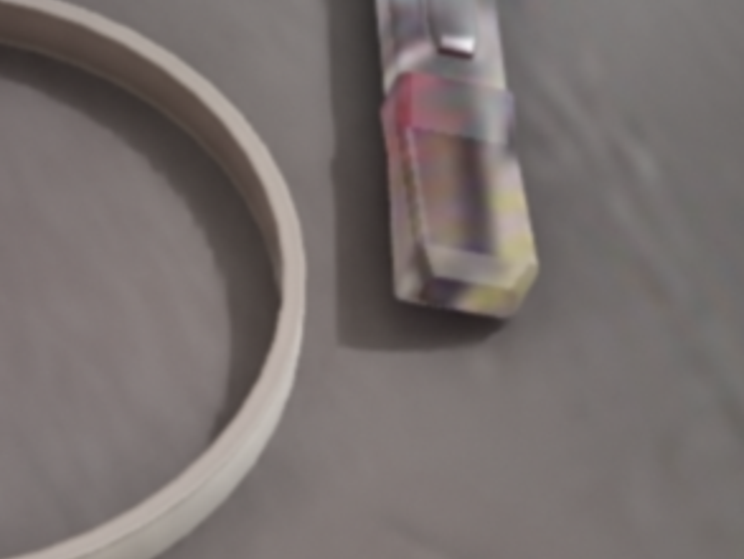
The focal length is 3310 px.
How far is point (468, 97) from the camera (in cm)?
34.1
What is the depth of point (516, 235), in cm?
33.0
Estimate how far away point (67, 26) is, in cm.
34.9
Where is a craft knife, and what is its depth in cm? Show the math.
Position in the image: (430, 67)
Edge pixels: (381, 109), (512, 99)
Size in the image = sqrt((512 - 381)^2 + (109 - 99)^2) = 131 px
Physical size ≈ 1.4 cm
Depth = focal length * physical size / size in the image = 3310 * 1.4 / 131 = 35.4 cm
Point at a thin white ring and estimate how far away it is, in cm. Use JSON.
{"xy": [97, 54], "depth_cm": 35.0}
